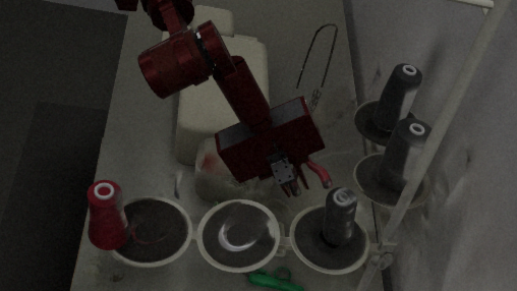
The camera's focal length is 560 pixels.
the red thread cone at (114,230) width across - 0.043 m
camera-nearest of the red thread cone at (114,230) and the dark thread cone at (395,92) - the red thread cone
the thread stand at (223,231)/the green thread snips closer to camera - the thread stand
